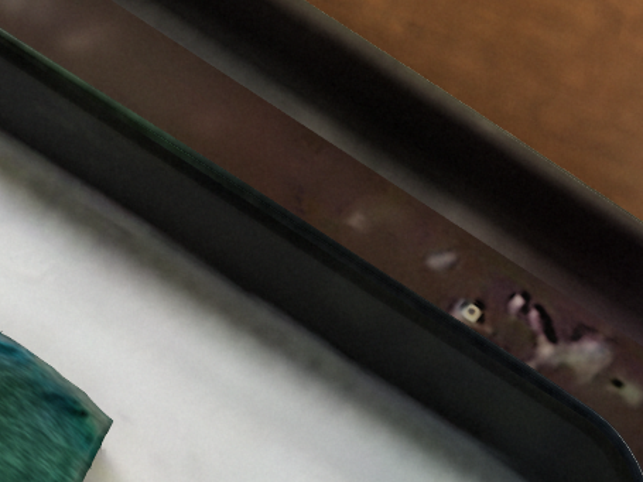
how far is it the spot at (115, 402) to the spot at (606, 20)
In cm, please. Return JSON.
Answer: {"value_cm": 15.3}
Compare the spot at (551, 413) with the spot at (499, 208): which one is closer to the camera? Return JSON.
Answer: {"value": "spot at (551, 413)"}
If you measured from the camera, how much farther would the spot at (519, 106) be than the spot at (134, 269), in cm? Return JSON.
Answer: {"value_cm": 4.7}
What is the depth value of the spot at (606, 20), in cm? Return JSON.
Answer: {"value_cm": 35.5}
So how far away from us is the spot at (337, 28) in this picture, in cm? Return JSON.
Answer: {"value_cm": 31.9}
